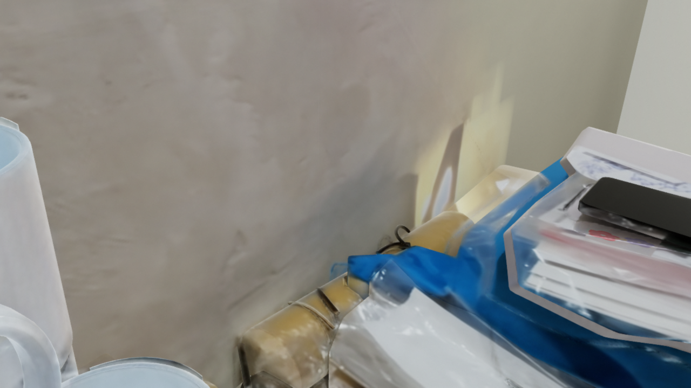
point column 334, row 371 depth value: 0.63 m
far object point column 516, row 277 vs point column 532, row 355: point column 532, row 355
point column 56, row 332 compared to point column 297, row 378, nearer: point column 56, row 332
deeper object, the black phone seen at column 611, row 206 vs point column 560, row 178: point column 560, row 178
point column 475, row 328 depth value: 0.68 m
